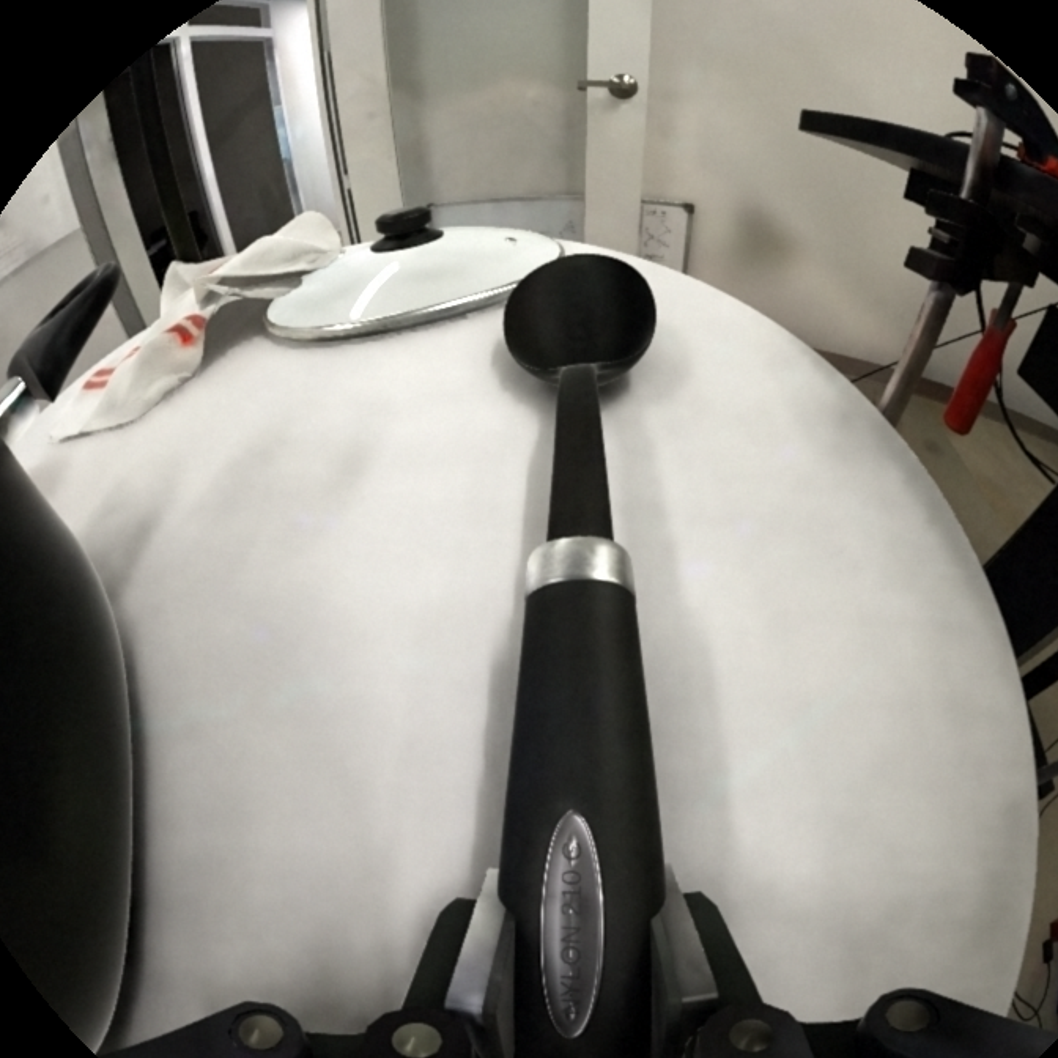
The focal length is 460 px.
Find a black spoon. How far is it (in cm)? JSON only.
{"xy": [561, 828], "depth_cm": 6.3}
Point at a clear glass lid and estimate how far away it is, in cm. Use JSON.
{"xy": [369, 301], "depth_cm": 23.5}
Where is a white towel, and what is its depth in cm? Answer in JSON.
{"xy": [186, 309], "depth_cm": 26.2}
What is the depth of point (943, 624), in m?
0.126
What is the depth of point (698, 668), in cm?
12.1
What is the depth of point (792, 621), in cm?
12.9
